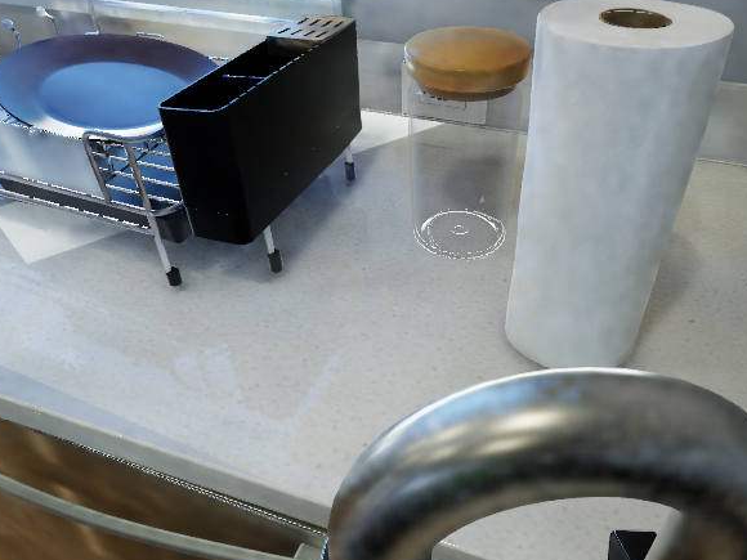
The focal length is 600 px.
- Jaw opening for the glass jar @ column 460, row 223 in inches?
- 4.2 inches
- The silver paper towel stand @ column 702, row 558 is how far from the camera in inches?
- 1.9 inches
